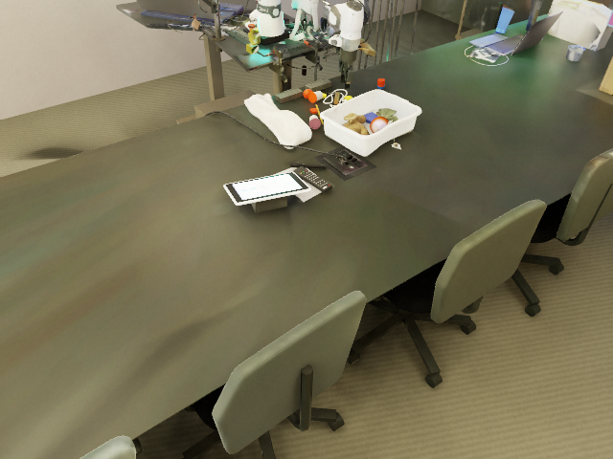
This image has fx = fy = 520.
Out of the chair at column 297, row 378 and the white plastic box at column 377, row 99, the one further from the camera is the white plastic box.
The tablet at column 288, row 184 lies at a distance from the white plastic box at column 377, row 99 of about 0.74 m.
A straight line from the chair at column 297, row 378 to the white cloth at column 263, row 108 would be 1.31 m long.
